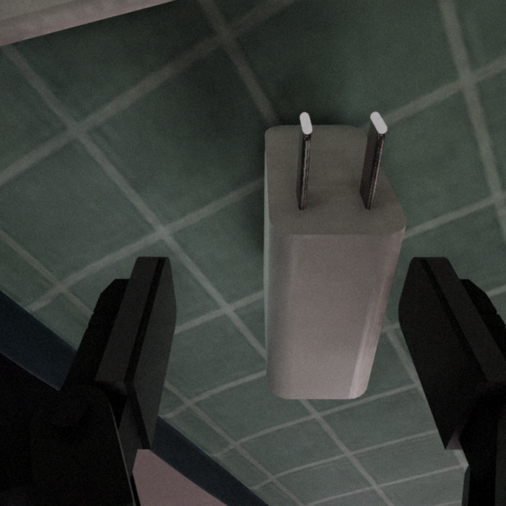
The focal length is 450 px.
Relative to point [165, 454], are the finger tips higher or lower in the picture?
Higher.
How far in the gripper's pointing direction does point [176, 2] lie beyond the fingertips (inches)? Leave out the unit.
1.4
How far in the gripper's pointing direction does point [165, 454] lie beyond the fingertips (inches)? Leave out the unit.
1.4
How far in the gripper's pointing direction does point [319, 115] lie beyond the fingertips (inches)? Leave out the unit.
1.4
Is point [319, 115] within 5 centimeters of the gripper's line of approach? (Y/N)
Y.
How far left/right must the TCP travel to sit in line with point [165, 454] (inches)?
left: 2.1
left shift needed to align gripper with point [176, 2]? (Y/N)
Y.
